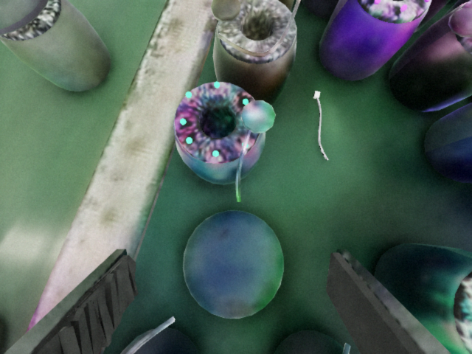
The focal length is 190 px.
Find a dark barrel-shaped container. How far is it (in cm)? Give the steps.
Position in the image: (214, 122)
Opposite edges: (199, 176), (238, 86)
Apparent size = √((238 - 199)² + (176 - 86)²) = 98 px
Real size ≈ 5.1 cm
Distance from the camera = focal length × real size / apparent size = 190 × 5.1 / 98 = 9.9 cm
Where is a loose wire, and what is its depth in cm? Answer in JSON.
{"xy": [316, 96], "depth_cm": 14.6}
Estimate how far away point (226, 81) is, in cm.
12.1
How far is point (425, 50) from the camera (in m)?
0.120
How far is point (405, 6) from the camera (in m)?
0.103
